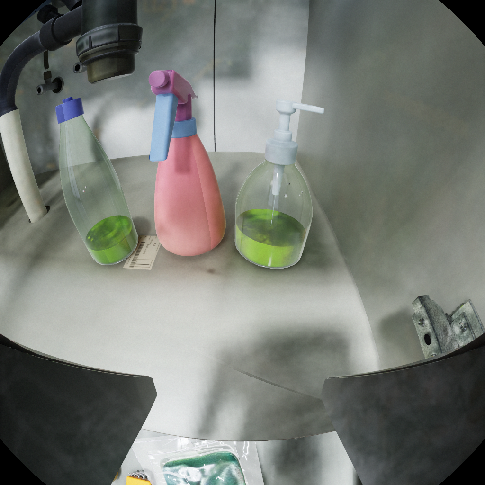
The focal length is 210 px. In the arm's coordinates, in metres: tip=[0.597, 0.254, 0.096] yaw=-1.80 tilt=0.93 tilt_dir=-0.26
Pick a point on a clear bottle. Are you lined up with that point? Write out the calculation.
Clear bottle: at (108, 226)
Where the gripper would land, going straight down: (236, 404)
Error right in the image: about -0.141 m
Error up in the image: about 0.147 m
Image right, in the arm's axes = (cos(yaw), sin(yaw)) = (cos(-1.80), sin(-1.80)) = (-0.227, -0.974)
Image up, in the arm's axes = (-sin(yaw), cos(yaw)) = (0.974, -0.227)
Move = error right * image right + error up * image up = -0.141 * (-0.227, -0.974) + 0.147 * (0.974, -0.227) = (0.175, 0.104) m
New position = tip + move = (0.597, 0.254) + (0.175, 0.104) = (0.772, 0.358) m
Length of the move = sqrt(0.175^2 + 0.104^2) = 0.204 m
Lined up (within 0.02 m)? 0.204 >= 0.02, so no
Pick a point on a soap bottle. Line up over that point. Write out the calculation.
Soap bottle: at (284, 213)
Where the gripper would land, going straight down: (236, 404)
Error right in the image: about 0.040 m
Error up in the image: about 0.145 m
Image right, in the arm's axes = (cos(yaw), sin(yaw)) = (cos(-1.80), sin(-1.80)) = (-0.227, -0.974)
Image up, in the arm's axes = (-sin(yaw), cos(yaw)) = (0.974, -0.227)
Move = error right * image right + error up * image up = 0.040 * (-0.227, -0.974) + 0.145 * (0.974, -0.227) = (0.132, -0.072) m
New position = tip + move = (0.597, 0.254) + (0.132, -0.072) = (0.729, 0.182) m
Length of the move = sqrt(0.132^2 + (-0.072)^2) = 0.150 m
Already lined up (within 0.02 m)? 0.150 >= 0.02, so no
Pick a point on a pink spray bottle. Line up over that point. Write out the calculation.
Pink spray bottle: at (175, 146)
Where the gripper would land, going straight down: (236, 404)
Error right in the image: about -0.060 m
Error up in the image: about 0.178 m
Image right, in the arm's axes = (cos(yaw), sin(yaw)) = (cos(-1.80), sin(-1.80)) = (-0.227, -0.974)
Image up, in the arm's axes = (-sin(yaw), cos(yaw)) = (0.974, -0.227)
Move = error right * image right + error up * image up = -0.060 * (-0.227, -0.974) + 0.178 * (0.974, -0.227) = (0.187, 0.018) m
New position = tip + move = (0.597, 0.254) + (0.187, 0.018) = (0.784, 0.272) m
Length of the move = sqrt(0.187^2 + 0.018^2) = 0.188 m
Already lined up (within 0.02 m)? 0.188 >= 0.02, so no
